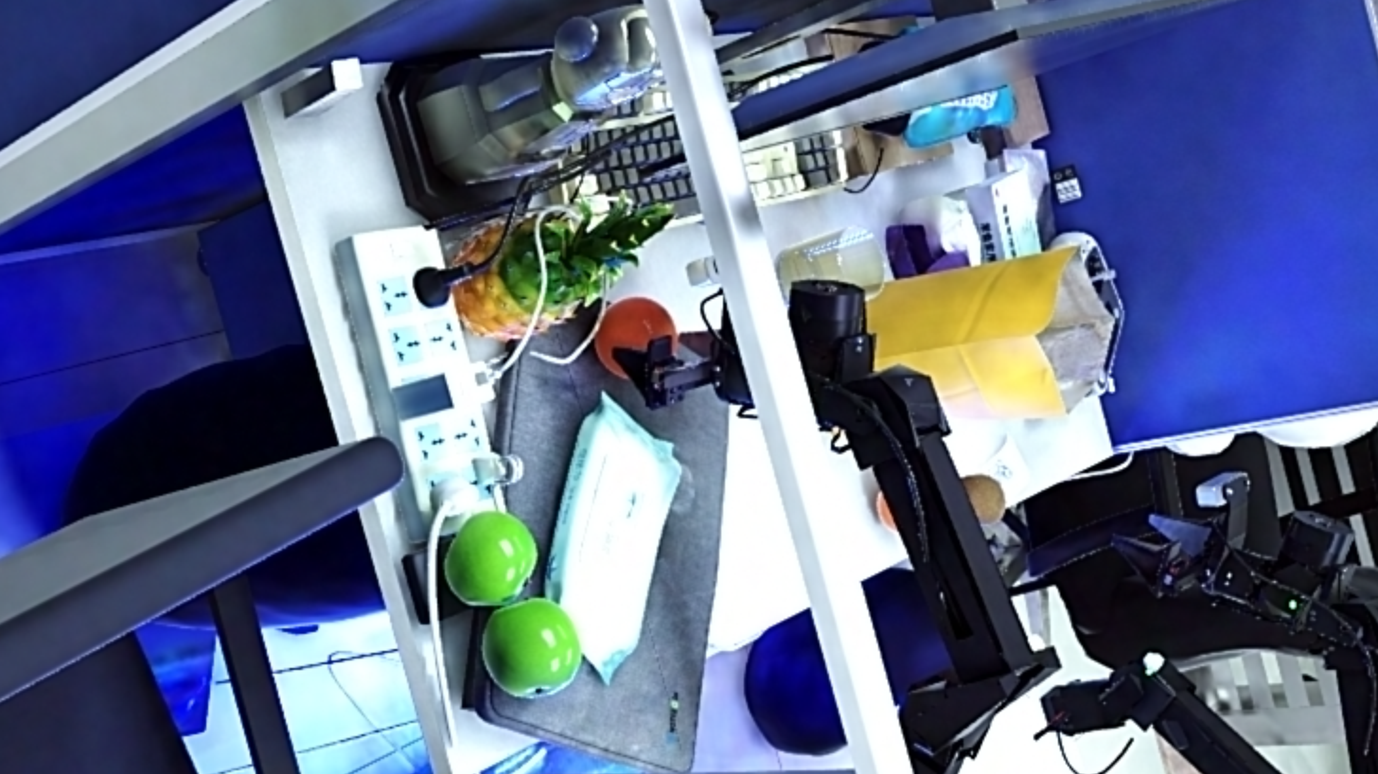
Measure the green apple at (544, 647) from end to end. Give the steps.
Physical size ≈ 7.8 cm
Endpoints: (483, 647), (581, 647)
Apparent size = 581 − 483 = 98 px
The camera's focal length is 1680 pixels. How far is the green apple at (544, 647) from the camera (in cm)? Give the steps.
Distance from the camera = focal length × physical size / apparent size = 1680 × 7.8 / 98 = 133.7 cm
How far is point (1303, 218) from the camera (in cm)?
198.4
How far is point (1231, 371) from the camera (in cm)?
208.4
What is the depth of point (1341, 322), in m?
1.98
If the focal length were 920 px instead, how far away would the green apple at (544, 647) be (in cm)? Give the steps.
Distance from the camera = focal length × physical size / apparent size = 920 × 7.8 / 98 = 73.2 cm
